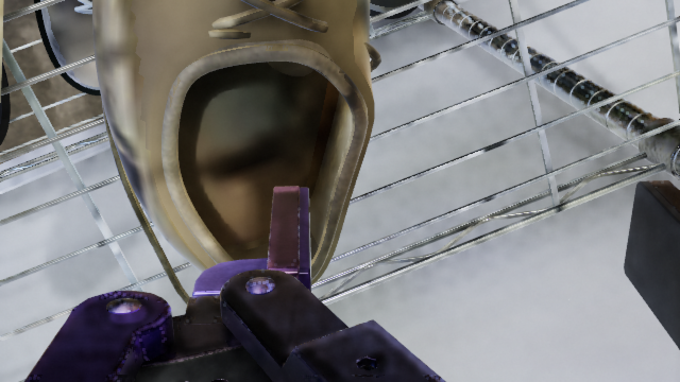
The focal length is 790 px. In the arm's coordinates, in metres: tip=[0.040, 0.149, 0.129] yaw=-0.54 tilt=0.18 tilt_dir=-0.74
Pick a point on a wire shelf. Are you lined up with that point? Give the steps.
Wire shelf: at (630, 120)
Spot straight below the gripper: (333, 58)
Offset right in the image: about 0.224 m
Offset up in the image: about -0.092 m
Image right, in the arm's axes = (cos(yaw), sin(yaw)) = (cos(-0.54), sin(-0.54)) = (0.858, -0.514)
Image up, in the arm's axes = (-sin(yaw), cos(yaw)) = (0.514, 0.858)
Move = offset right * image right + offset up * image up = 0.224 * (0.858, -0.514) + (-0.092) * (0.514, 0.858) = (0.145, -0.194) m
Target = tip + move = (0.040, 0.149) + (0.145, -0.194) = (0.185, -0.045) m
Distance to move = sqrt(0.145^2 + (-0.194)^2) = 0.242 m
Lined up (within 0.02 m)? 0.242 >= 0.02, so no
